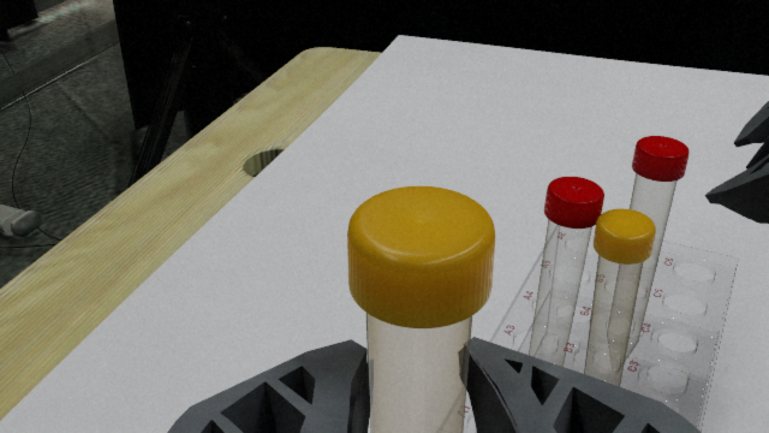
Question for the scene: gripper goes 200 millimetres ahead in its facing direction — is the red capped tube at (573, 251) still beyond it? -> no
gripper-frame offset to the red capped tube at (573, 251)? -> 0.066 metres right / 0.041 metres down / 0.161 metres forward
